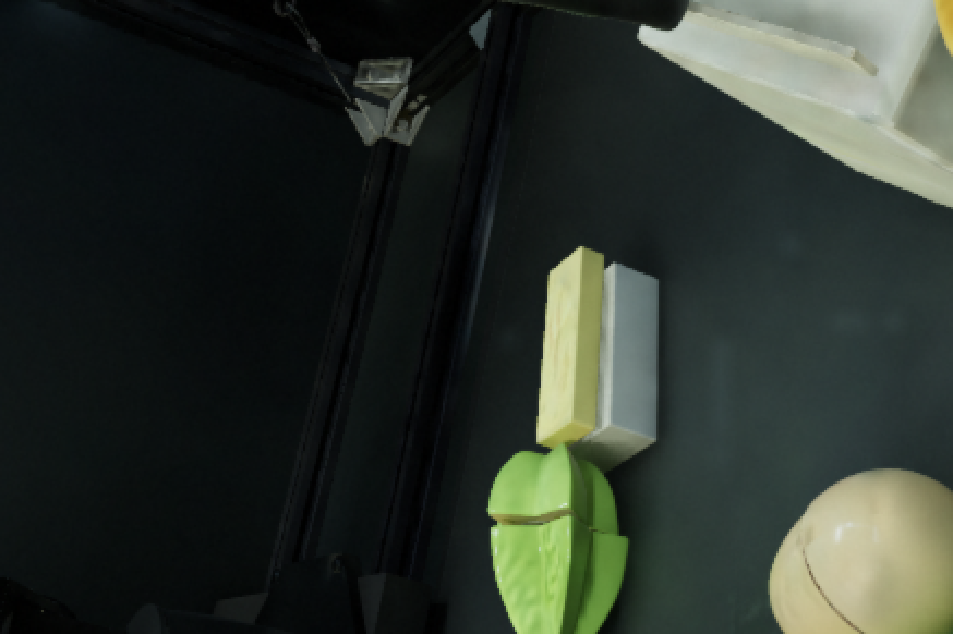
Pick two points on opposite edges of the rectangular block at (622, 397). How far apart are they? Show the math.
True size ~ 7.7 cm
Opposite edges: (607, 470), (648, 274)
Apparent size = sqrt((648 - 607)**2 + (470 - 274)**2) = 200 px
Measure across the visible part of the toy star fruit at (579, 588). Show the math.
True size ~ 4.2 cm
Opposite edges: (504, 600), (621, 582)
Apparent size = sqrt((621 - 504)**2 + (600 - 582)**2) = 118 px
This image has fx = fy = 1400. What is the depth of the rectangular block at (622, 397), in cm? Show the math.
Distance = focal length * true size / apparent size = 1400 * 7.7 / 200 = 53.9 cm
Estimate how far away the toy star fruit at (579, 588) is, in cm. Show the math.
Distance = focal length * true size / apparent size = 1400 * 4.2 / 118 = 49.8 cm
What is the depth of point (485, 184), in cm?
74.6
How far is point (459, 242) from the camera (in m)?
0.722
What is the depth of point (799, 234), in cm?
46.9
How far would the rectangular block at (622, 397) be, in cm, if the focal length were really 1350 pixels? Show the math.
Distance = focal length * true size / apparent size = 1350 * 7.7 / 200 = 52.0 cm
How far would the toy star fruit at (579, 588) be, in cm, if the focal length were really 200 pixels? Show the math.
Distance = focal length * true size / apparent size = 200 * 4.2 / 118 = 7.1 cm
